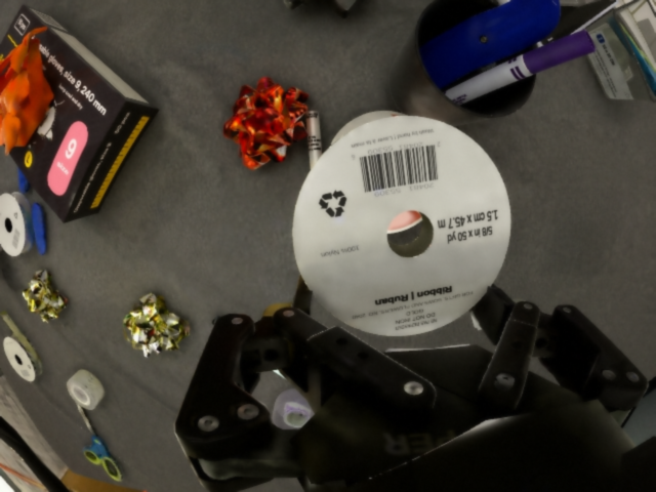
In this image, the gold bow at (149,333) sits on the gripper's left.
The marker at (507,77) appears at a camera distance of 6.2 inches.
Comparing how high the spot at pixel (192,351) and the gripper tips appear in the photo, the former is lower.
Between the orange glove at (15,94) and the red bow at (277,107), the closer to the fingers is the red bow.
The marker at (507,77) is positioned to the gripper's right.
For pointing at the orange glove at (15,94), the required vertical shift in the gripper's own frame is up.
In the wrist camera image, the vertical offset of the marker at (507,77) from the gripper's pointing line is 4.8 inches up.
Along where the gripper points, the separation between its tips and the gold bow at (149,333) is 3.2 inches.
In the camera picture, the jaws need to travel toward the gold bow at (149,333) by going down.
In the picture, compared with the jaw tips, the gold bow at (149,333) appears lower.
